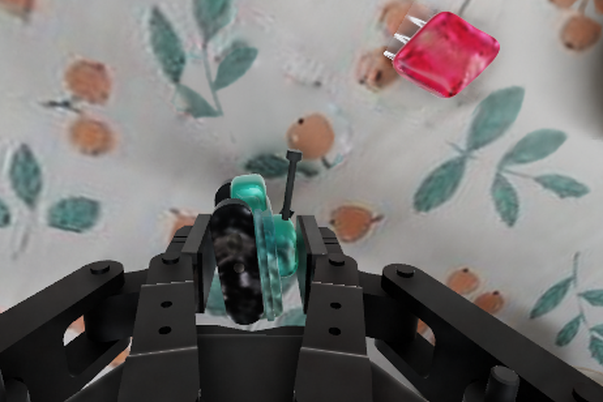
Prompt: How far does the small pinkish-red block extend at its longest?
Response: 5.4 centimetres

